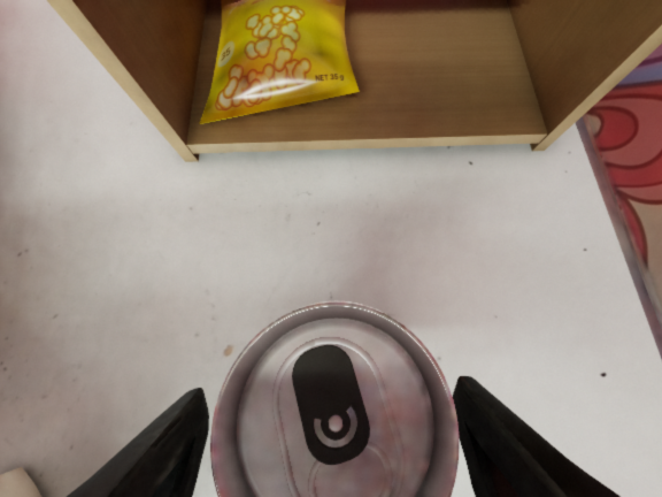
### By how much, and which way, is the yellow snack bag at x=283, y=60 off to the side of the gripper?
3.4cm left.

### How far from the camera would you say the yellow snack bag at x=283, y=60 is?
22.2cm.

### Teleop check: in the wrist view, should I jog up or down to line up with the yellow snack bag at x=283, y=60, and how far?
11.7cm up.

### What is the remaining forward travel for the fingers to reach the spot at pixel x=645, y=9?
13.5cm.

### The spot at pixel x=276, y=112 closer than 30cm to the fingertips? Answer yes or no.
Yes.

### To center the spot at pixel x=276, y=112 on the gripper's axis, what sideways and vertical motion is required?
4.4cm left, 8.1cm up.

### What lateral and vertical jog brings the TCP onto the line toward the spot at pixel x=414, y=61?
7.9cm right, 12.2cm up.

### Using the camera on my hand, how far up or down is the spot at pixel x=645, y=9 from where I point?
13.4cm up.

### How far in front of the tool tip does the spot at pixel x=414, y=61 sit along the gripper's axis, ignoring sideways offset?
24.3cm.

